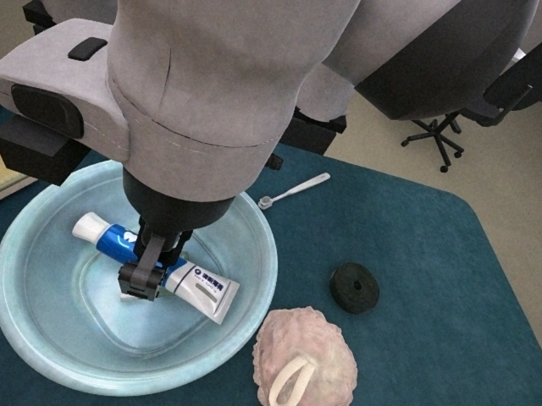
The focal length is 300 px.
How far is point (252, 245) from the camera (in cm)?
37.8
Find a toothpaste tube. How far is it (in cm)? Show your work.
Position in the image: (205, 297)
Endpoints: (190, 303), (207, 270)
Apparent size = sqrt((207 - 190)**2 + (303 - 270)**2) = 37 px
Real size ~ 4.2 cm
Depth = focal length * real size / apparent size = 300 * 4.2 / 37 = 34.1 cm
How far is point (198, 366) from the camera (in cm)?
25.7
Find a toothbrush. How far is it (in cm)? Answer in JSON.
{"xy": [265, 202], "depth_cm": 49.9}
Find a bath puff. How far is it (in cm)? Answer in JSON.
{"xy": [284, 364], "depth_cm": 30.8}
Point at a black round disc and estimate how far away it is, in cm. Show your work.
Position in the image: (354, 300)
Endpoints: (335, 269), (373, 307)
Apparent size = sqrt((373 - 335)**2 + (307 - 269)**2) = 54 px
Real size ~ 7.9 cm
Depth = focal length * real size / apparent size = 300 * 7.9 / 54 = 43.9 cm
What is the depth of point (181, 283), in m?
0.33
